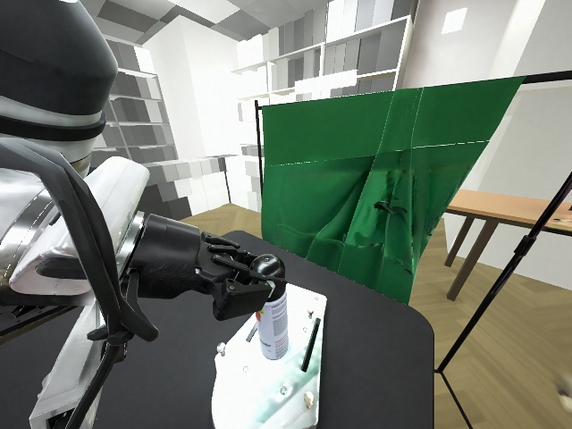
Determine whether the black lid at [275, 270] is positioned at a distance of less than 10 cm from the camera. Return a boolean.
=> false
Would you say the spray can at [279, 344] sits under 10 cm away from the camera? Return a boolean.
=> false
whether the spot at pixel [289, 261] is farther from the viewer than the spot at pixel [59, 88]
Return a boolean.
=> true
